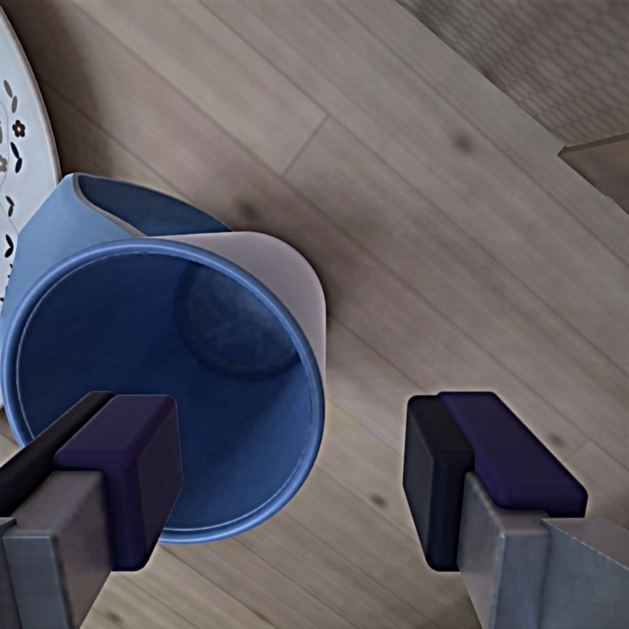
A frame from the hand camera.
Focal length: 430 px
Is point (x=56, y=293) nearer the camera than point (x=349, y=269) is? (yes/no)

yes

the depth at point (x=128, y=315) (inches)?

6.0 in

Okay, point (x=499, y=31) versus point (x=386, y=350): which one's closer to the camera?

point (x=499, y=31)

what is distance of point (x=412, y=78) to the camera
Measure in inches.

6.7 in

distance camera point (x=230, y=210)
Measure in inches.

7.5 in

